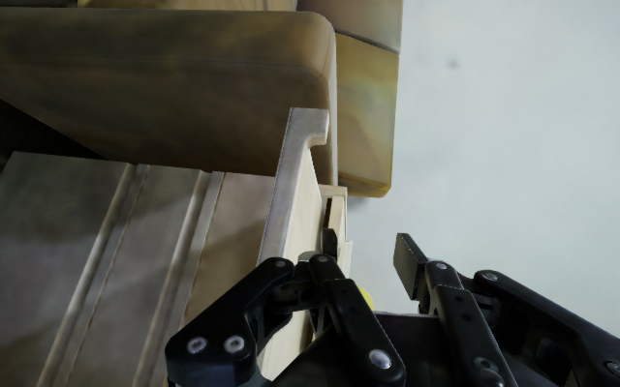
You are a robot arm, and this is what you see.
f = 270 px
- Forward distance along the approach axis, fingertips to the surface at (186, 84)?
- 24.5 centimeters
- How far forward, along the gripper's axis, is the surface at (173, 289) from the tips of the jaws?
- 19.2 centimeters
- Work out how far left or right the surface at (186, 84) is from the claw.
- left by 21.7 centimeters
